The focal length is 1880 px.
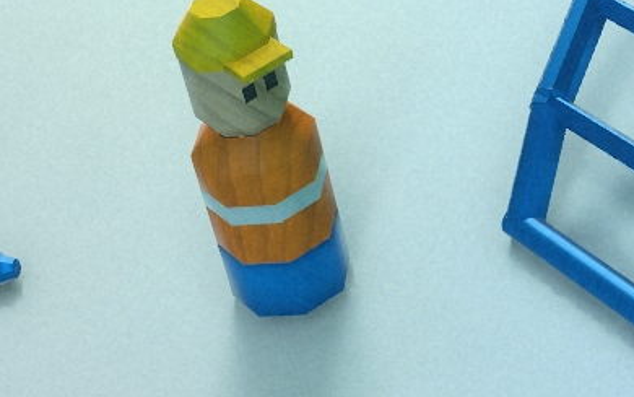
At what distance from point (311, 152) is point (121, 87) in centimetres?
9.7

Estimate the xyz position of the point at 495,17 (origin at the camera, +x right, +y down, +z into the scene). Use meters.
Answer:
(0.038, -0.039, 0.402)

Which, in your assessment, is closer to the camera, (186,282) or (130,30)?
(186,282)

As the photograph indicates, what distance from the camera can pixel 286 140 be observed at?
32.1 cm

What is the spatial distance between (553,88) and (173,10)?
11.9 cm

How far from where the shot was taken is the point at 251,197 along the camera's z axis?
0.322 metres

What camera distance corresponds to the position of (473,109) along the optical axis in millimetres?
378

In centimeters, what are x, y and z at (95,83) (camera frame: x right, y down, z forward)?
(-4.9, -2.5, 41.4)

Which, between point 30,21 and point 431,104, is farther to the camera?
point 30,21

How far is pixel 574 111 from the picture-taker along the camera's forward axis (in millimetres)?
338

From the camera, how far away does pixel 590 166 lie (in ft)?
1.169

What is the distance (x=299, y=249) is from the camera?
0.331 meters

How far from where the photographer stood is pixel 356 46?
0.404 m

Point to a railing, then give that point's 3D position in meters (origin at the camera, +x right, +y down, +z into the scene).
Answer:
(599, 280), at (0.048, 0.014, 0.322)

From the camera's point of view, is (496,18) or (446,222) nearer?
(446,222)

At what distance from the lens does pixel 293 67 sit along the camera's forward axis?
1.322 feet

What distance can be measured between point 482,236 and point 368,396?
1.71 inches

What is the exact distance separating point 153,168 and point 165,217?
0.017 metres
